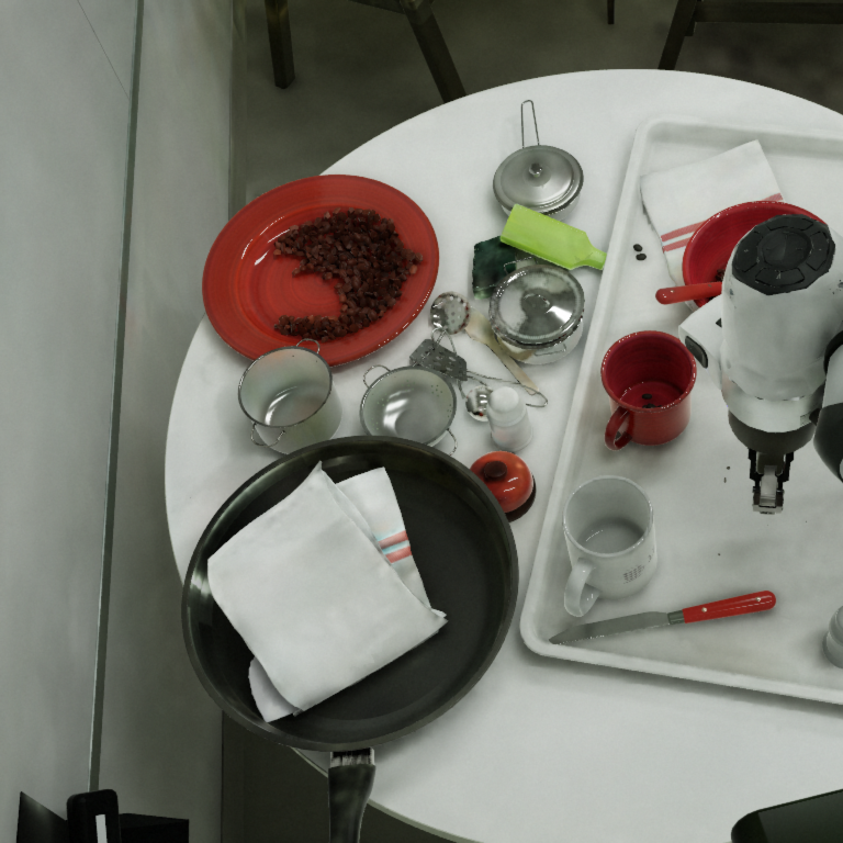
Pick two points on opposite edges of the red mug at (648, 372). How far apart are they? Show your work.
Physical size ≈ 11.3 cm
Edges: (646, 330), (652, 445)
Size in the image = √((652 − 646)² + (445 − 330)²) = 115 px
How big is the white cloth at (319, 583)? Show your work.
Physical size ≈ 18.0 cm
Edges: (284, 498), (359, 681)
Size in the image = √((359 − 284)² + (681 − 498)²) = 198 px
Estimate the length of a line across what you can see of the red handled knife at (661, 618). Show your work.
Physical size ≈ 21.1 cm
Edges: (549, 639), (775, 598)
Size in the image = √((775 − 549)² + (639 − 598)²) = 230 px
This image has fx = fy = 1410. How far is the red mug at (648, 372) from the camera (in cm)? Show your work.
Distance from the camera = focal length × physical size / size in the image = 1410 × 11.3 / 115 = 138.5 cm
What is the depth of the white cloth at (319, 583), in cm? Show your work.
Distance from the camera = focal length × physical size / size in the image = 1410 × 18.0 / 198 = 128.2 cm
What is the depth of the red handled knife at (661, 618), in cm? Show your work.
Distance from the camera = focal length × physical size / size in the image = 1410 × 21.1 / 230 = 129.4 cm
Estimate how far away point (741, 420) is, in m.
1.108
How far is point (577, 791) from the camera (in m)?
1.231
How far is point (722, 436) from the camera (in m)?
1.390
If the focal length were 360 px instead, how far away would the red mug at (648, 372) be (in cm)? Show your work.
Distance from the camera = focal length × physical size / size in the image = 360 × 11.3 / 115 = 35.4 cm
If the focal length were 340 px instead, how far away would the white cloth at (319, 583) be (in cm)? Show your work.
Distance from the camera = focal length × physical size / size in the image = 340 × 18.0 / 198 = 30.9 cm
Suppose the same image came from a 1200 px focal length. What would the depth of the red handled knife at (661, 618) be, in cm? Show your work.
Distance from the camera = focal length × physical size / size in the image = 1200 × 21.1 / 230 = 110.1 cm
